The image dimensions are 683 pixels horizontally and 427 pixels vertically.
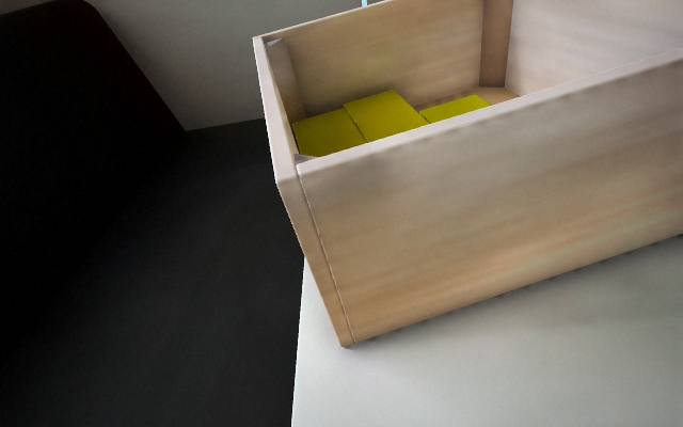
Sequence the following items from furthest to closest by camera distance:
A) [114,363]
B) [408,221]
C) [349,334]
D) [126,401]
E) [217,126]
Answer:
1. [217,126]
2. [114,363]
3. [126,401]
4. [349,334]
5. [408,221]

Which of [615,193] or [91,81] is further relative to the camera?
[91,81]

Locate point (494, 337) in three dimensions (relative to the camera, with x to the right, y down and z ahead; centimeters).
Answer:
(4.3, 3.5, 9.8)

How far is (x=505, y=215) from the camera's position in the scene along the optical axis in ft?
0.280

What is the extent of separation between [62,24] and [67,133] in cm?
22.5

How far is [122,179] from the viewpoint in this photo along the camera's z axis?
0.693 meters

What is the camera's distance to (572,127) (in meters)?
0.074

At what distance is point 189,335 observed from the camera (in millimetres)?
427

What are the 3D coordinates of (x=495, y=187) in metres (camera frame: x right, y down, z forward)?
(0.035, -0.006, 0.079)

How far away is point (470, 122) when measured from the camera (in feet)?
0.221

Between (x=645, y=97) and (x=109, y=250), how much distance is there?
2.274ft

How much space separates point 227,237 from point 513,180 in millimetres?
527

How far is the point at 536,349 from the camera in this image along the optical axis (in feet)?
0.308

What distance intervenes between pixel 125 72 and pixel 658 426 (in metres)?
0.959

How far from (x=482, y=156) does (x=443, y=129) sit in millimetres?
12

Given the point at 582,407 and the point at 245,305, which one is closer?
the point at 582,407

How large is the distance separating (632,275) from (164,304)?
0.504 m

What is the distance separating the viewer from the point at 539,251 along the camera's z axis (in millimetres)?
98

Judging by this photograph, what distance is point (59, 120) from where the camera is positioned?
0.598 meters

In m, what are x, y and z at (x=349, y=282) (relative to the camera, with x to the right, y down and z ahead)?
(0.002, 0.017, 0.087)

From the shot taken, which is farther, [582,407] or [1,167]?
[1,167]

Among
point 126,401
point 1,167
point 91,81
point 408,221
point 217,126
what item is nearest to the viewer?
point 408,221

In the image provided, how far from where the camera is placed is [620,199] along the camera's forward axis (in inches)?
3.63
